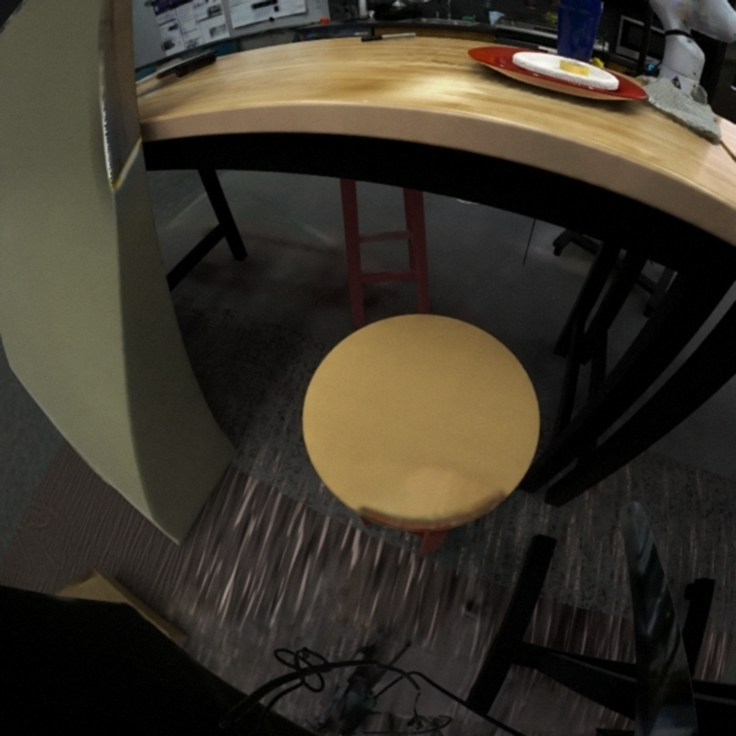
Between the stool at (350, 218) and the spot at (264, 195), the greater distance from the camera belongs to the spot at (264, 195).
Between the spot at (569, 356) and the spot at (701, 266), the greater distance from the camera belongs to the spot at (569, 356).
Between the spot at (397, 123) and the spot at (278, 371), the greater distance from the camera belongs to the spot at (278, 371).
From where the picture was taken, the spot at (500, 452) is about 439 millimetres away.
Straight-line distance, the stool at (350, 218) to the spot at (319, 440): 722 millimetres.
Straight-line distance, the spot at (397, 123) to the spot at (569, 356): 889 millimetres.
